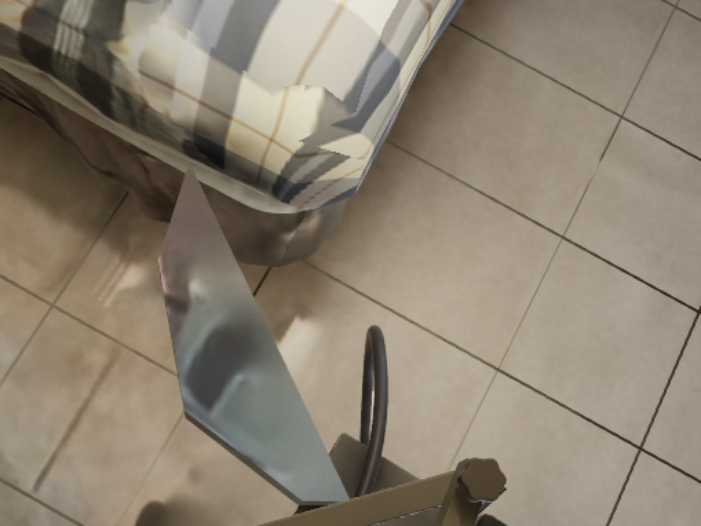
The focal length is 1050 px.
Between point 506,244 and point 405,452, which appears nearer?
point 405,452

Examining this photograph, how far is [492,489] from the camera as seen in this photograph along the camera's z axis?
61.6 cm

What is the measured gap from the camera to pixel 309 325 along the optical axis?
6.623ft

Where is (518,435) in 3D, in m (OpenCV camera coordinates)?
(0.321, 0.331, 2.011)

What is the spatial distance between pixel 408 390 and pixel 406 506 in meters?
1.363

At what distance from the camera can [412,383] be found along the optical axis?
79.25 inches

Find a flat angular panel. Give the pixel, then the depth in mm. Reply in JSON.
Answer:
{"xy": [241, 382], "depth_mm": 1140}

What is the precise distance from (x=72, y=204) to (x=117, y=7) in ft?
2.350

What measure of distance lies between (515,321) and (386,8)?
0.854 metres

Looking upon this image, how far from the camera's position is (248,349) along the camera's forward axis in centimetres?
115.2

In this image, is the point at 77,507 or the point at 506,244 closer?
the point at 77,507

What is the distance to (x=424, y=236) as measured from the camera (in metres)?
2.107

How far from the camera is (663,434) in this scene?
205.2 centimetres

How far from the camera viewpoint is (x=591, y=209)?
2.175 m

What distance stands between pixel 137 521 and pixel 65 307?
0.418m

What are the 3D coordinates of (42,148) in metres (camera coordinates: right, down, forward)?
(-0.605, -0.226, 2.051)

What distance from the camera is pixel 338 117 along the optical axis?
4.670ft

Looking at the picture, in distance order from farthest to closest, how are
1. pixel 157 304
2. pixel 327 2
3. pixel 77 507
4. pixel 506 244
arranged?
pixel 506 244, pixel 157 304, pixel 77 507, pixel 327 2
